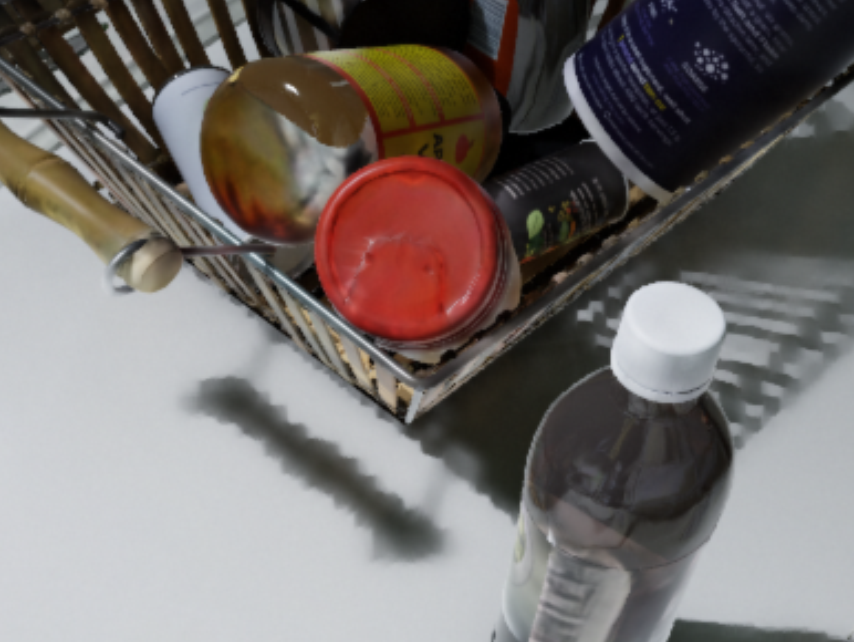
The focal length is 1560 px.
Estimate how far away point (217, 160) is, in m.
0.60
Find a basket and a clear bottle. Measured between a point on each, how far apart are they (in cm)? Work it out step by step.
Basket: at (49, 184), depth ≈ 49.7 cm
Clear bottle: at (578, 623), depth ≈ 52.2 cm
Difference in the image plane ≈ 21.9 cm
Depth difference = 52.2 - 49.7 = 2.5 cm
Total distance = sqrt(difference in the image plane^2 + depth difference^2) = sqrt(21.9^2 + 2.5^2) = 22.0 cm
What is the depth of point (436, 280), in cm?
54.4
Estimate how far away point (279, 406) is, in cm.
64.8
